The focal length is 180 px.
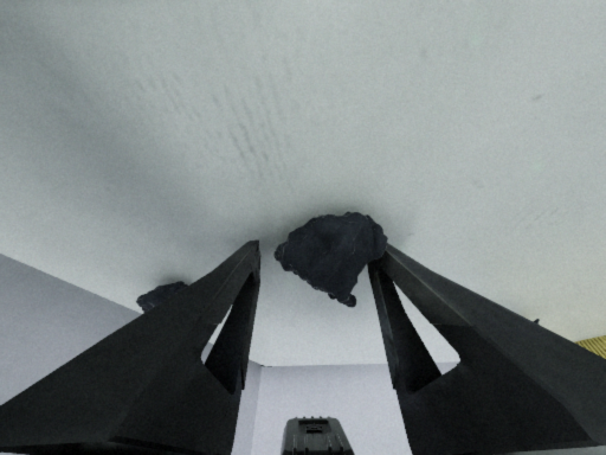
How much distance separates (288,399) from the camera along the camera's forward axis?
500 mm

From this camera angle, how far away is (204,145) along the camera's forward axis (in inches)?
2.65

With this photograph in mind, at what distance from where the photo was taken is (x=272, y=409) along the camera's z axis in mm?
492

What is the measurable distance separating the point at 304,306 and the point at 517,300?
0.20 metres

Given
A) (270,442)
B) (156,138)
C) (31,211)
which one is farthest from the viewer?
(270,442)

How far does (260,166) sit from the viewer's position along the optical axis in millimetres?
74

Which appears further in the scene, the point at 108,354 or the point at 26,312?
the point at 26,312

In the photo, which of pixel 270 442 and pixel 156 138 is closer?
pixel 156 138

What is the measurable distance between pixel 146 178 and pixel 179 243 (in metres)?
0.04

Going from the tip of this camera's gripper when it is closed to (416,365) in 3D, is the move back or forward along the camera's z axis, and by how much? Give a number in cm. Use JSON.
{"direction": "back", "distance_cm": 3.0}

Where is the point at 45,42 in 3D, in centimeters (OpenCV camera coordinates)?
(-6.8, -4.9, 4.8)

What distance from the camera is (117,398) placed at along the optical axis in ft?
0.09

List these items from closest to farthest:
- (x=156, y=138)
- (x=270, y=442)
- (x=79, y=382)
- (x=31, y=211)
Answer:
(x=79, y=382) < (x=156, y=138) < (x=31, y=211) < (x=270, y=442)

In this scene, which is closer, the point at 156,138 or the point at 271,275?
the point at 156,138

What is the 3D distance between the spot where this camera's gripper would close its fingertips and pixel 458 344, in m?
0.07

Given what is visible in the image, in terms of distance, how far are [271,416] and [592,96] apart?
0.71 meters

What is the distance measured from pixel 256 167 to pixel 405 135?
0.06 meters

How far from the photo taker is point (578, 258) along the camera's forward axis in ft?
0.40

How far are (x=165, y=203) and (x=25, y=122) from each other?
4.5cm

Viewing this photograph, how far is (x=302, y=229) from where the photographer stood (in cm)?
9.3

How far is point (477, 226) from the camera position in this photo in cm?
10.0

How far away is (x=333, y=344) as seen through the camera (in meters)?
0.31

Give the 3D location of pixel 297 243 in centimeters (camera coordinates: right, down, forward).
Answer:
(-0.3, 0.8, 8.8)

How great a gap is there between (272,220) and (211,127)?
0.05 m

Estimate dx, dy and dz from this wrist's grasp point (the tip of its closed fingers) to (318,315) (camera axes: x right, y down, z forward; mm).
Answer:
(11, 86, 103)

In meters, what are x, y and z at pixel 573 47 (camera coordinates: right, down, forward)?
(0.072, -0.048, 0.049)

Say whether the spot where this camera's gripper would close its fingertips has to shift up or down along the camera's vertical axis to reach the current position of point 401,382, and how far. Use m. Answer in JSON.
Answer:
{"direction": "down", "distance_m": 0.047}
